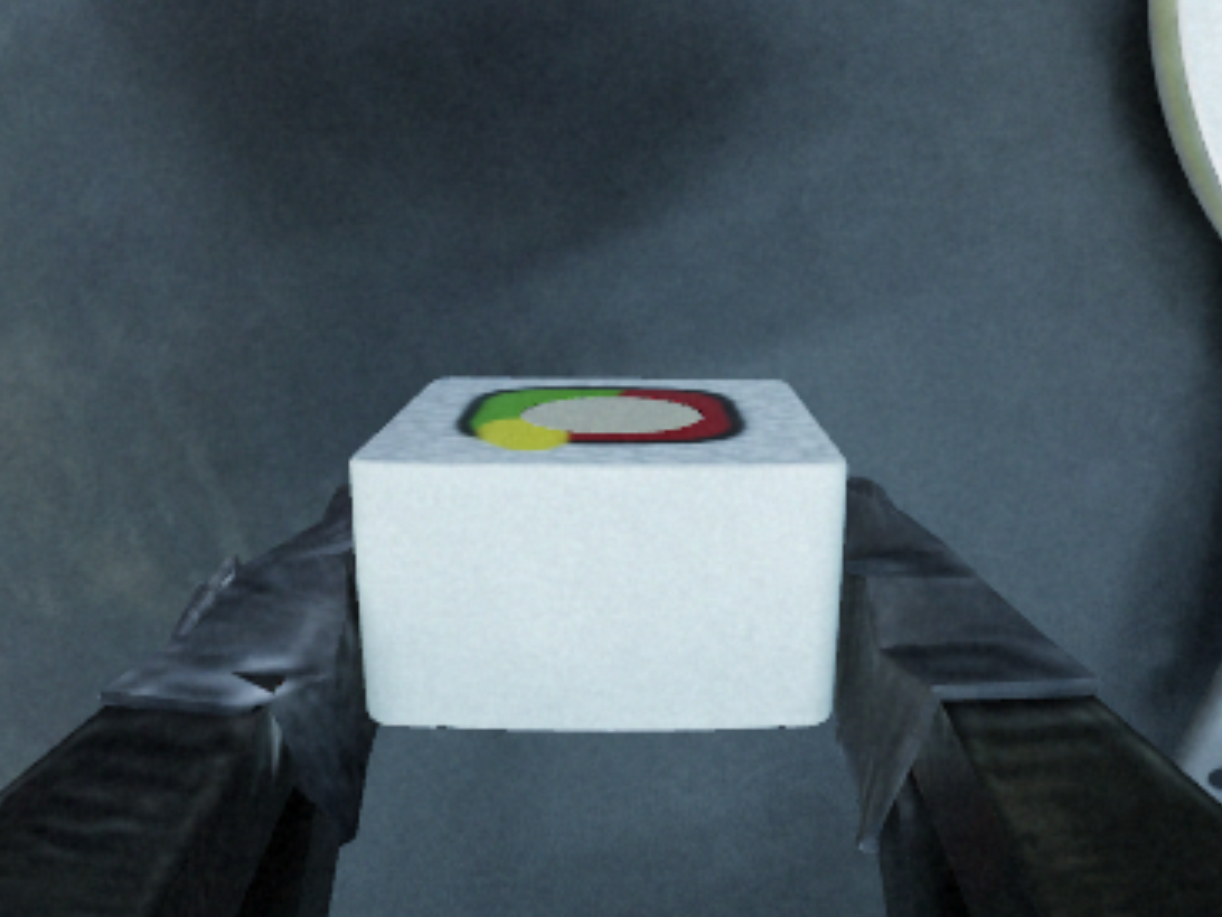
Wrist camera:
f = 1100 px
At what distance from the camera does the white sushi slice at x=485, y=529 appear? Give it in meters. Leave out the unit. 0.078
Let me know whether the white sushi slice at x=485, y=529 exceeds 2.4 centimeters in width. Yes
